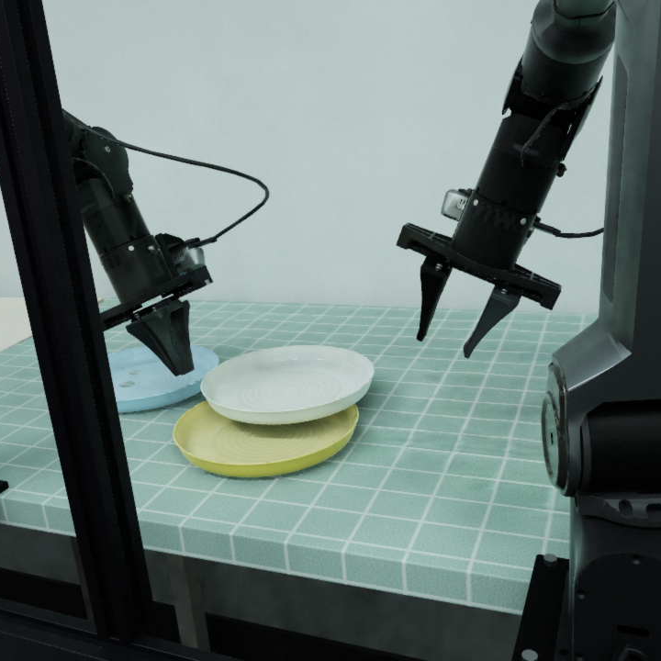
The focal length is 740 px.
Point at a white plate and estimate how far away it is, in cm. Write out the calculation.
Position in the image: (318, 395)
Edge pixels: (203, 395), (373, 374)
Span in the image = √((373 - 203)² + (395 - 374)²) = 171 px
Physical span ≈ 18.2 cm
Distance = focal length × physical span / span in the image = 740 × 18.2 / 171 = 78.8 cm
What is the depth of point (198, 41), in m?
1.11
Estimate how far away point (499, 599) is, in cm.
51.4
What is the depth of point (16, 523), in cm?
67.2
